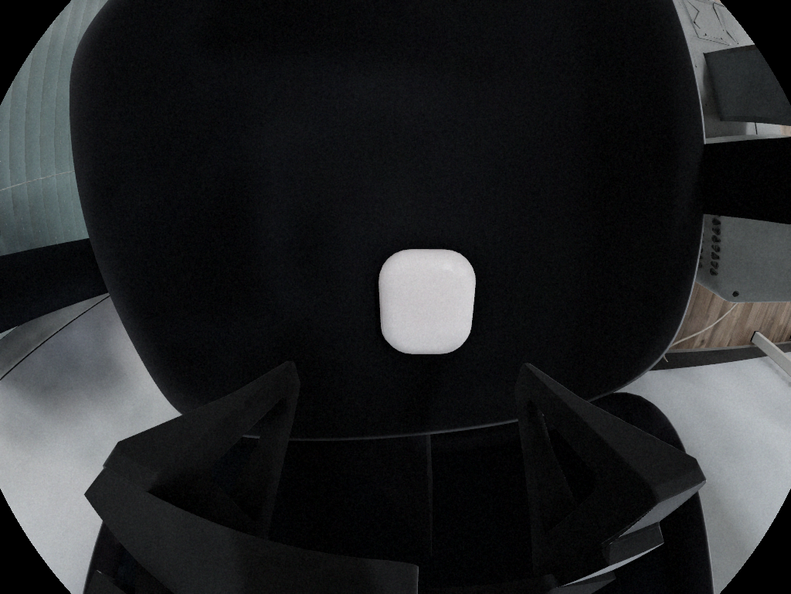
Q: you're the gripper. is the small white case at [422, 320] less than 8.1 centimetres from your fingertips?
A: Yes.
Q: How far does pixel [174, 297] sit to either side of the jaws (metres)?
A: 0.178 metres to the left.
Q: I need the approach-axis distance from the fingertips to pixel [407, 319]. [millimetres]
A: 50 millimetres.
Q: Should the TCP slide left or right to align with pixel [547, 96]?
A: Right.
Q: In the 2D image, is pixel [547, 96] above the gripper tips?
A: Yes.
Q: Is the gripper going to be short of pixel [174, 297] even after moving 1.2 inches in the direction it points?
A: Yes.
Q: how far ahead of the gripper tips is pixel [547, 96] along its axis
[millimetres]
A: 80 millimetres.
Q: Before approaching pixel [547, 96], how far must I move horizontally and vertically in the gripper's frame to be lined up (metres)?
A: 0.072 metres to the right, 0.116 metres up.
